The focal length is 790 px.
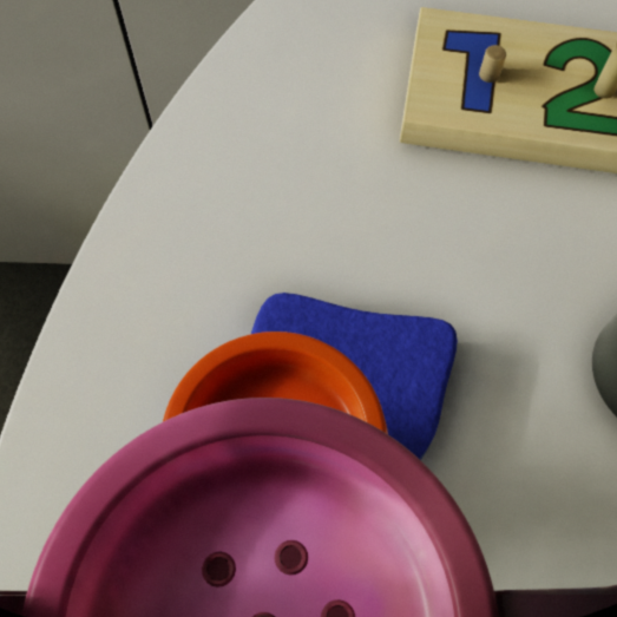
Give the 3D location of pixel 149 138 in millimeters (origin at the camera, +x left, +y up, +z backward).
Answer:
(58, 62, -288)

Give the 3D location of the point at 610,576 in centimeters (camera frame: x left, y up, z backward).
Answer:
(-8.6, -7.6, -22.5)

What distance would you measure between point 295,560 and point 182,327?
0.560ft

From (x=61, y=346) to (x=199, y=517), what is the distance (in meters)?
0.173

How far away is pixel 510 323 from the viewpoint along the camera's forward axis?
0.844 ft

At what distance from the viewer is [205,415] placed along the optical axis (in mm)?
91

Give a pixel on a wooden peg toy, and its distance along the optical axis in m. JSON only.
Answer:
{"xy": [485, 105], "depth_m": 0.277}

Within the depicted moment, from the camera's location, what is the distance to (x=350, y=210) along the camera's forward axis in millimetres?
275

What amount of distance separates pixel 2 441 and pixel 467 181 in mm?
177

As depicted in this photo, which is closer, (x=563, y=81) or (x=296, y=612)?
(x=296, y=612)

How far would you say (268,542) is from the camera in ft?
0.305

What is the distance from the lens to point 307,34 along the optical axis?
12.15 inches

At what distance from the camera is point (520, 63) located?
11.23 inches

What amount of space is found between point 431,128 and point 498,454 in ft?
0.374

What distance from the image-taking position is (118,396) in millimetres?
247

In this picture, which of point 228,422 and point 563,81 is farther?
point 563,81

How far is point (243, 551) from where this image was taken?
0.093m

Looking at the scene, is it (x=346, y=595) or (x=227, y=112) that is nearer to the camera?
(x=346, y=595)
